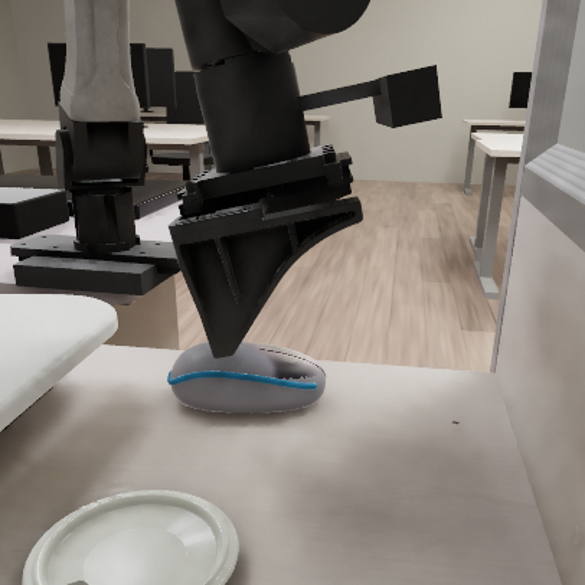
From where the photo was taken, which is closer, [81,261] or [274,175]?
[274,175]

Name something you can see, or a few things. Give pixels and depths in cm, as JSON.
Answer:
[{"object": "mouse", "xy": [264, 381], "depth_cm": 39.0}]

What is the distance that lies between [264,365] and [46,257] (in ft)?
1.239

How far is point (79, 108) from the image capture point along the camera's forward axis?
0.588 metres

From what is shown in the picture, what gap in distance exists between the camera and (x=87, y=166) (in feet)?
2.018

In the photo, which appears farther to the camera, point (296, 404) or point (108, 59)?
point (108, 59)

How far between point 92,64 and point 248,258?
334mm

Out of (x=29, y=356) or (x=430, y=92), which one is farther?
(x=29, y=356)

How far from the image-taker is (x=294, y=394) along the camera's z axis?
39.6 cm

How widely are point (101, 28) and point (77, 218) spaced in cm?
19.4

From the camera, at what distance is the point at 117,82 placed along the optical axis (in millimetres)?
593

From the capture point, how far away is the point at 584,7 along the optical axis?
364 mm

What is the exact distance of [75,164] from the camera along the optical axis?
0.610 meters

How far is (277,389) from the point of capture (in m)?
0.393

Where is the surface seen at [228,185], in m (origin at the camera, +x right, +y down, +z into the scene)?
(-0.035, -0.057, 0.341)

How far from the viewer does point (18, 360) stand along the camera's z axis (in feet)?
1.117

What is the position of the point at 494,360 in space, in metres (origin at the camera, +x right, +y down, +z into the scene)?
(0.155, 0.053, 0.465)

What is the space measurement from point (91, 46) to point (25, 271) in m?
0.229
